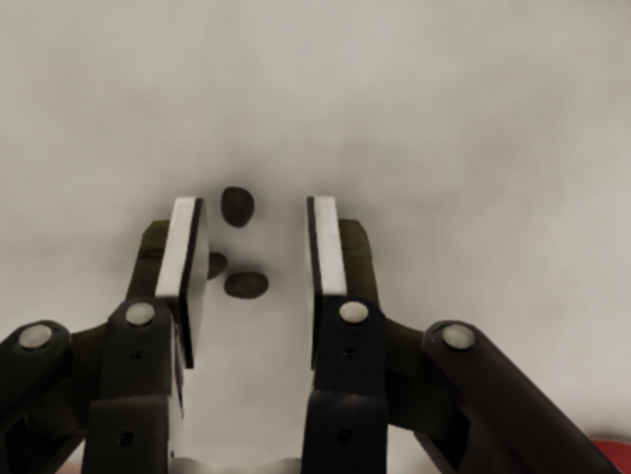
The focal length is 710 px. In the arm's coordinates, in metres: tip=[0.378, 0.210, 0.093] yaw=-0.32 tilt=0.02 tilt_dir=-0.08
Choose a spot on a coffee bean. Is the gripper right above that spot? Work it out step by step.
Coffee bean: pixel (238, 211)
Where the gripper would land: (255, 205)
Error right in the image ~ -0.004 m
Error up in the image ~ 0.002 m
Image right, in the arm's axes = (cos(yaw), sin(yaw)) = (cos(-0.32), sin(-0.32)) = (0.949, -0.315)
Image up, in the arm's axes = (-sin(yaw), cos(yaw)) = (0.315, 0.949)
Move = error right * image right + error up * image up = -0.004 * (0.949, -0.315) + 0.002 * (0.315, 0.949) = (-0.003, 0.003) m
Goal = tip + move = (0.378, 0.210) + (-0.003, 0.003) = (0.375, 0.213) m
Distance to move = sqrt((-0.003)**2 + 0.003**2) = 0.004 m
Lined up (within 0.02 m)? 0.004 < 0.02, so yes
